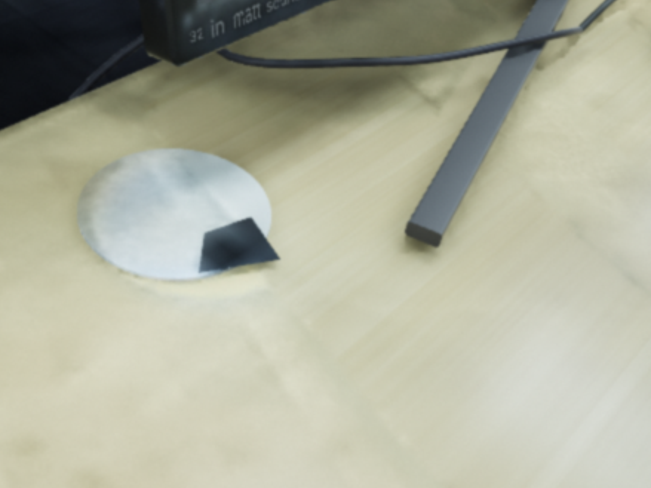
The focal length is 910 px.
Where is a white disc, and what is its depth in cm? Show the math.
Position in the image: (160, 227)
Endpoints: (80, 231), (268, 198)
Apparent span = sqrt((268 - 80)^2 + (231 - 198)^2) = 191 px
Actual span: about 7.7 cm
Distance = focal length * actual span / apparent span = 910 * 7.7 / 191 = 36.7 cm
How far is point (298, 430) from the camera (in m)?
0.295
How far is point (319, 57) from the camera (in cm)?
47.4
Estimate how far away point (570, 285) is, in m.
0.365
